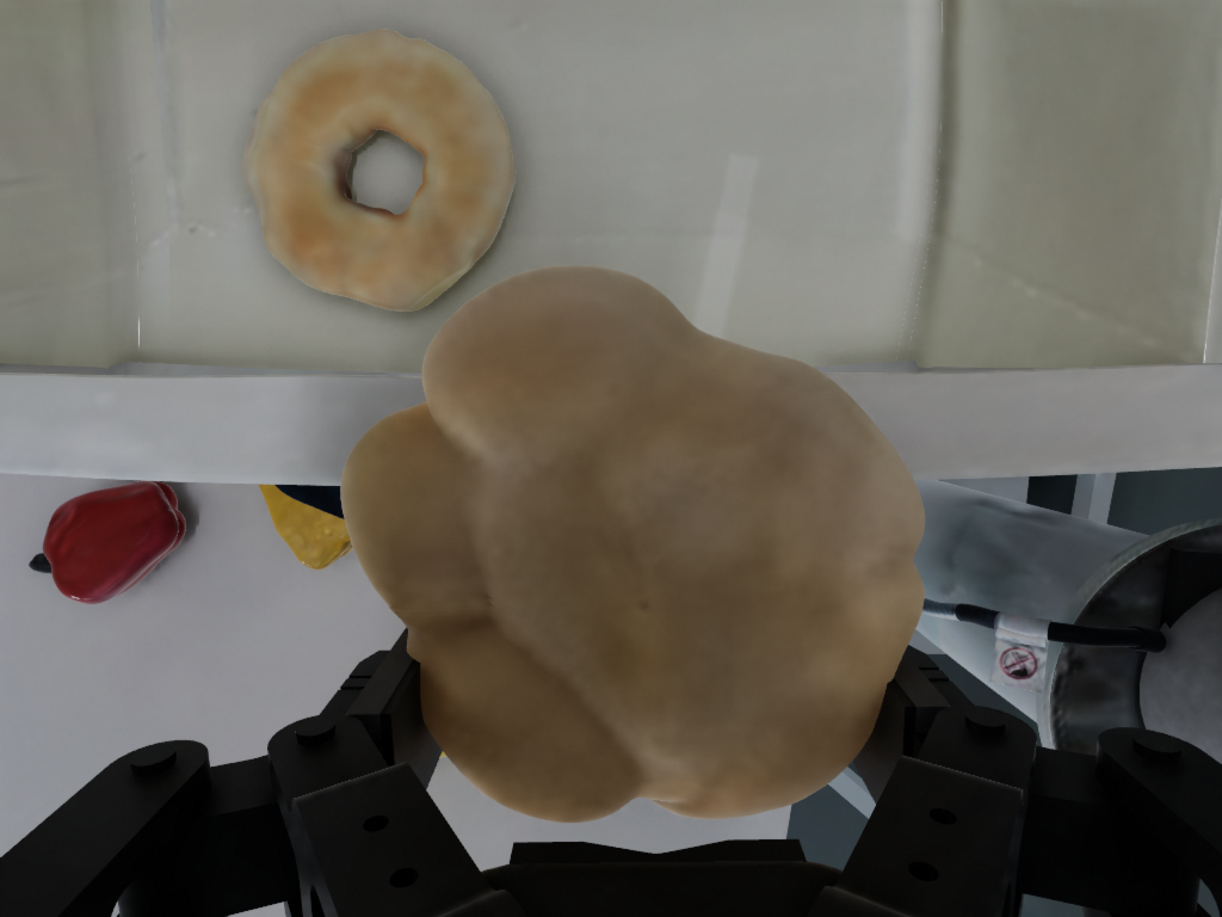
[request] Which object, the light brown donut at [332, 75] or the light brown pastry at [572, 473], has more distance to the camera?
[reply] the light brown donut
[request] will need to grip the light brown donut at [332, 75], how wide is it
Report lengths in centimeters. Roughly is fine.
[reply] Something like 10 cm.
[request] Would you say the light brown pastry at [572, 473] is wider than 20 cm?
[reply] No.
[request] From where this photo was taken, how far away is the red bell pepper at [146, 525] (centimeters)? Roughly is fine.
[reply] Around 44 cm.
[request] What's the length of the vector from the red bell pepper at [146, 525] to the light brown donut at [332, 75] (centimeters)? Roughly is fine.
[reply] Around 29 cm, point to point.
